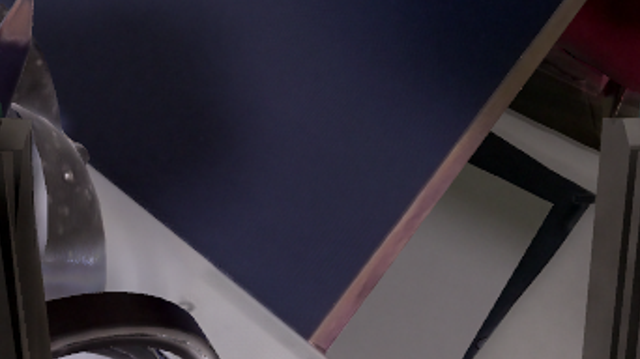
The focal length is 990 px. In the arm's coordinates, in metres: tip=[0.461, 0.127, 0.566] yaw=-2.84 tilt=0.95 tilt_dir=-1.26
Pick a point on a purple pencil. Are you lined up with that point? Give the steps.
Purple pencil: at (2, 70)
Going straight down, the gripper lands: below the image
Error right in the image ≈ -0.065 m
Error up in the image ≈ 0.087 m
Image right, in the arm's axes = (cos(yaw), sin(yaw)) = (cos(-2.84), sin(-2.84)) = (-0.955, -0.297)
Image up, in the arm's axes = (-sin(yaw), cos(yaw)) = (0.297, -0.955)
Move = error right * image right + error up * image up = -0.065 * (-0.955, -0.297) + 0.087 * (0.297, -0.955) = (0.088, -0.064) m
New position = tip + move = (0.461, 0.127) + (0.088, -0.064) = (0.549, 0.063) m
Length of the move = sqrt(0.088^2 + (-0.064)^2) = 0.109 m
Lined up (within 0.02 m)? 0.109 >= 0.02, so no
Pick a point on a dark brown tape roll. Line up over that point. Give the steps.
Dark brown tape roll: at (139, 326)
Going straight down, the gripper lands: below the image
Error right in the image ≈ -0.039 m
Error up in the image ≈ 0.045 m
Image right, in the arm's axes = (cos(yaw), sin(yaw)) = (cos(-2.84), sin(-2.84)) = (-0.955, -0.297)
Image up, in the arm's axes = (-sin(yaw), cos(yaw)) = (0.297, -0.955)
Move = error right * image right + error up * image up = -0.039 * (-0.955, -0.297) + 0.045 * (0.297, -0.955) = (0.051, -0.031) m
New position = tip + move = (0.461, 0.127) + (0.051, -0.031) = (0.512, 0.096) m
Length of the move = sqrt(0.051^2 + (-0.031)^2) = 0.060 m
Already lined up (within 0.02 m)? 0.060 >= 0.02, so no
